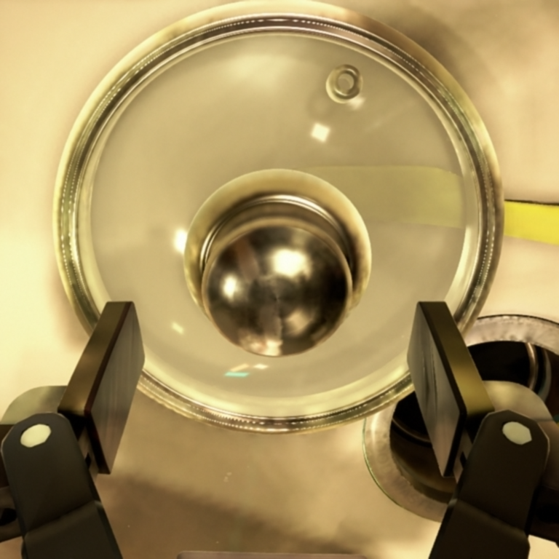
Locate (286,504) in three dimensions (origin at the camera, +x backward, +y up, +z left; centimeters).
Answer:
(-24.3, -10.6, -0.3)

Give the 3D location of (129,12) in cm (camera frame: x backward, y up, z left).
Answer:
(-16.3, 8.5, 4.8)

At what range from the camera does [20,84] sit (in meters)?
0.170

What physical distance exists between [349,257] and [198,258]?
0.046 meters

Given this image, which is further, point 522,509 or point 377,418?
point 377,418

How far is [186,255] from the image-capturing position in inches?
6.35

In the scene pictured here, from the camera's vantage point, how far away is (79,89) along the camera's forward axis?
0.172 metres

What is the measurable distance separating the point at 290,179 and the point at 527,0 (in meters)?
0.096

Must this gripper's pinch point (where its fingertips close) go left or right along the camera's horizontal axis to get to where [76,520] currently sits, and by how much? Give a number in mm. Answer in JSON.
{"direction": "left", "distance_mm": 29}

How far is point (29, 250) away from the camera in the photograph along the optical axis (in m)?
0.193

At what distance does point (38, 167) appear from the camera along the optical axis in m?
0.181

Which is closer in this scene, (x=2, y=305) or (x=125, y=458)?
(x=2, y=305)

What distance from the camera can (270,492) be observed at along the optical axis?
9.46 inches

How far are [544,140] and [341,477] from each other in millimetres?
167

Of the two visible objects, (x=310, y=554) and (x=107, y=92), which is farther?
(x=107, y=92)

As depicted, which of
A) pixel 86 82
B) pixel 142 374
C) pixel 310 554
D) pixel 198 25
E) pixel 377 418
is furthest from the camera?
pixel 377 418

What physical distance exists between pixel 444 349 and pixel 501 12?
0.119 metres

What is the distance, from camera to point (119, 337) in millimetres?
120

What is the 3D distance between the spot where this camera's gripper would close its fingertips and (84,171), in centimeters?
8.0

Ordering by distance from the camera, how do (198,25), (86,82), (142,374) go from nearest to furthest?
1. (198,25)
2. (86,82)
3. (142,374)

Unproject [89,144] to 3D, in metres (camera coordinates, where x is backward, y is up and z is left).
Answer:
(-0.164, 0.043, 0.061)

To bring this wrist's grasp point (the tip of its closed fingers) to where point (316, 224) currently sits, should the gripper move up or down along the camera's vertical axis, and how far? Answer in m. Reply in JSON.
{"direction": "up", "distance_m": 0.024}

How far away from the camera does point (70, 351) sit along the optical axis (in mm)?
209

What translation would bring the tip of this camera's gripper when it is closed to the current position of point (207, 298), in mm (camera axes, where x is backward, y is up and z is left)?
(-1, 3, 20)

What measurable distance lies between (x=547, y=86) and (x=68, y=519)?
188mm

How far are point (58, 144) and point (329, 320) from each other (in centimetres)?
11.3

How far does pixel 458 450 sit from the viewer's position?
0.106 meters
